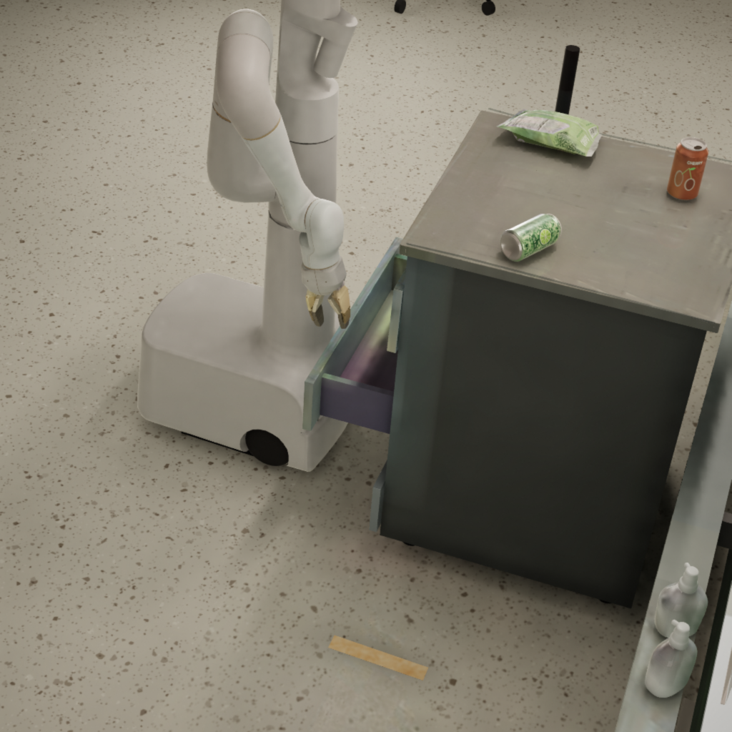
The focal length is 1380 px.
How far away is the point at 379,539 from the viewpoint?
3281mm

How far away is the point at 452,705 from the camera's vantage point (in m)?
2.91

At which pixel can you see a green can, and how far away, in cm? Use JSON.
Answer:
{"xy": [542, 231], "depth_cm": 267.4}

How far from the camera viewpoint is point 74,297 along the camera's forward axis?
12.989ft

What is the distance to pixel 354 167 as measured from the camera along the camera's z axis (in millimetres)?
4628

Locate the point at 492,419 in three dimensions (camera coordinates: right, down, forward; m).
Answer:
(0.266, 0.113, 2.894)

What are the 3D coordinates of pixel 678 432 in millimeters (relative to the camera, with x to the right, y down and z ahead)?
(623, 132, 2754)

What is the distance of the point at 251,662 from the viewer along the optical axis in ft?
9.74

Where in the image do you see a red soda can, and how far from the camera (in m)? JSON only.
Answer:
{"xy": [693, 165], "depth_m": 2.846}

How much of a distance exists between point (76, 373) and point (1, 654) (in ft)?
3.14

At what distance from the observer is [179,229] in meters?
4.27

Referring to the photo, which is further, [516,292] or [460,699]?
[460,699]

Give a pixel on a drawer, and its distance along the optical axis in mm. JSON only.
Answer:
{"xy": [393, 333], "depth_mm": 2839}

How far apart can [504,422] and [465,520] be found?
1.015ft

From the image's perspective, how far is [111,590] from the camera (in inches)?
122.19

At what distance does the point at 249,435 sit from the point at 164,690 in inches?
29.10

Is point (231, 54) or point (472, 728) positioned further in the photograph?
point (472, 728)

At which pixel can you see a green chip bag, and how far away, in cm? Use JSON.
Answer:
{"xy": [542, 124], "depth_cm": 301.2}

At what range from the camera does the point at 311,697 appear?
2.91 m

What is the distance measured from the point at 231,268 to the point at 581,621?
5.236 ft

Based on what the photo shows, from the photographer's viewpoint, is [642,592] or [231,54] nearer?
[231,54]
